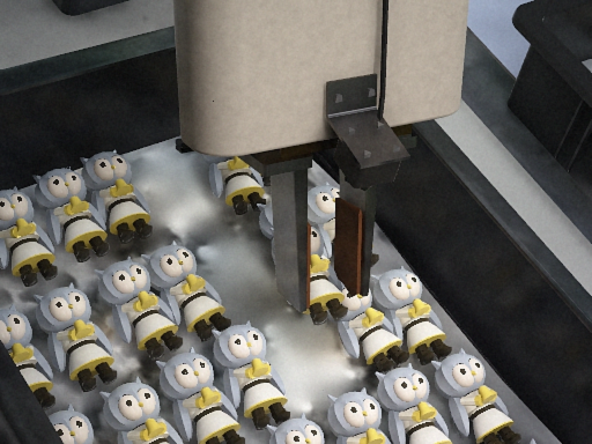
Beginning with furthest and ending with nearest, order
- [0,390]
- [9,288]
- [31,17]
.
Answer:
[31,17] > [9,288] > [0,390]

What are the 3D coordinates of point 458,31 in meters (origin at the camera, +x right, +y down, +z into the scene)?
(0.080, -0.094, 0.641)

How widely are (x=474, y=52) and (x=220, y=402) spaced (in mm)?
509

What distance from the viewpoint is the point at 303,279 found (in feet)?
2.18

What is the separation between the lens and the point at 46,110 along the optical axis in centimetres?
72.1

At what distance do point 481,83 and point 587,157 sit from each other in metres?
0.12

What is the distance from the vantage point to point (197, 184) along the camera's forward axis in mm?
793

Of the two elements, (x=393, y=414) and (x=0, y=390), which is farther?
(x=393, y=414)

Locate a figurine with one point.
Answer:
[137, 310]

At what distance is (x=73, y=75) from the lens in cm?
71.5

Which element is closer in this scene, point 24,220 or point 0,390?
point 0,390

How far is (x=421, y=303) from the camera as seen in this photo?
0.74m

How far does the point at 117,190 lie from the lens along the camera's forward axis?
74.3cm

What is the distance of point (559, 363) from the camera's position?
2.342 feet

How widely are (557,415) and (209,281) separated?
0.689 feet

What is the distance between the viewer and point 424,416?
694 millimetres

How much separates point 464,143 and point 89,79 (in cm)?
37.7

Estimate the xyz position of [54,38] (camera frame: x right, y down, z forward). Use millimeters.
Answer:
(-181, -138, 980)
